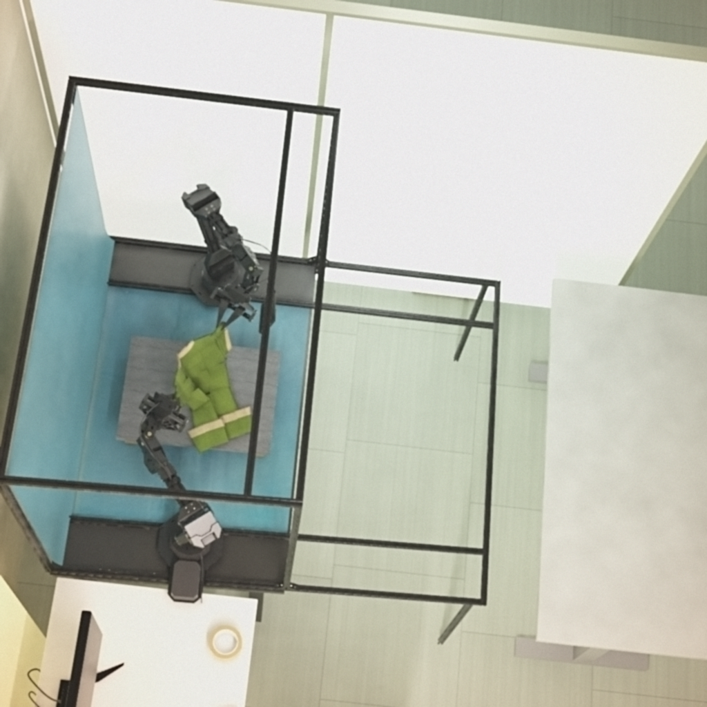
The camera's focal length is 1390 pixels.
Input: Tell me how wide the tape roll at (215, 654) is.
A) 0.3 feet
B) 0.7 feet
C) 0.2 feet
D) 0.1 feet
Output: A
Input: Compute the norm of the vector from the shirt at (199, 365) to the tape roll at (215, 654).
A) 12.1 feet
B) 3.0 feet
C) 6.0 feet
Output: B
